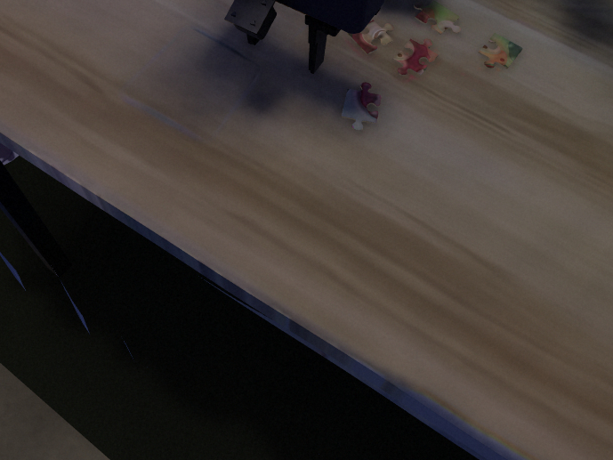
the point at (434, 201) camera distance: 48.1 cm
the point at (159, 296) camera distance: 121.1 cm
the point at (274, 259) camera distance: 45.2 cm
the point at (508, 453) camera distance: 39.8 cm
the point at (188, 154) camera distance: 49.0 cm
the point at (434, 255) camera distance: 46.0 cm
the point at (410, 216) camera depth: 47.4 cm
